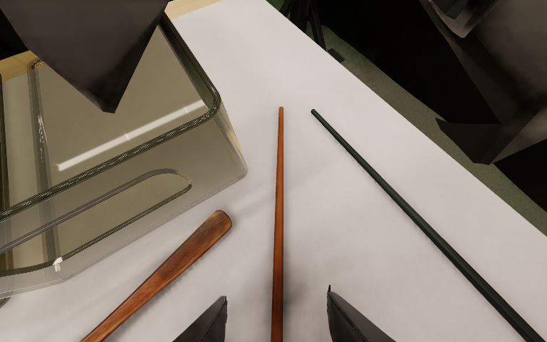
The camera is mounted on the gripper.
How much farther than the spot at (x=498, y=154) is the brown wooden chopstick @ (x=276, y=308) from the camera (centimeters)? Digits only.
Answer: 8.5
closest to cam between the dark chopstick @ (x=497, y=299) and the spot at (x=413, y=60)?
Answer: dark chopstick @ (x=497, y=299)
how far between the brown wooden chopstick @ (x=276, y=308) and the brown wooden spoon @ (x=183, y=254)
(in centimeters) Digits only.
Answer: 6.9
The brown wooden spoon @ (x=183, y=254) — depth (centimeters)? Digits only.
Answer: 10.8
Please give distance of the spot at (x=498, y=154) from the dark chopstick @ (x=497, y=299). (in centimeters) Digits only.
Answer: 16.6
The spot at (x=149, y=287) vs the spot at (x=345, y=18): is the first one farther from the camera?
Answer: no
depth of the spot at (x=452, y=253)
(in centimeters) Digits only.
Answer: 10.5
